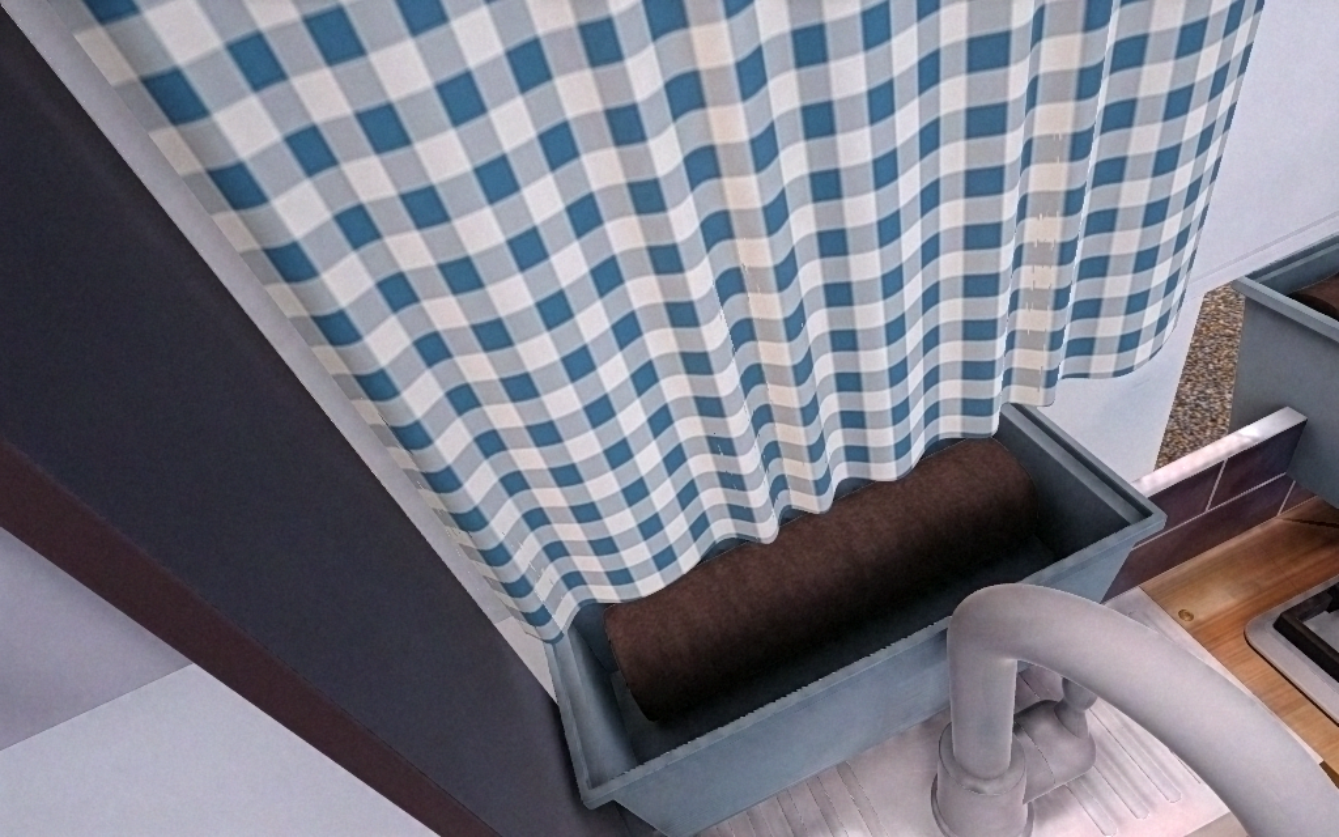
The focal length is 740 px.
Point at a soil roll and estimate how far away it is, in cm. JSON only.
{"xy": [762, 615], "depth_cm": 32.9}
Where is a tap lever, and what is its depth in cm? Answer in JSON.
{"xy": [1075, 742], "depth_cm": 34.2}
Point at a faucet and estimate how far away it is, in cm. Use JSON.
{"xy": [1228, 727], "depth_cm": 18.0}
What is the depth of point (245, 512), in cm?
13.7
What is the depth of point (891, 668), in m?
0.302
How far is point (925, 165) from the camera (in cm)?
20.5
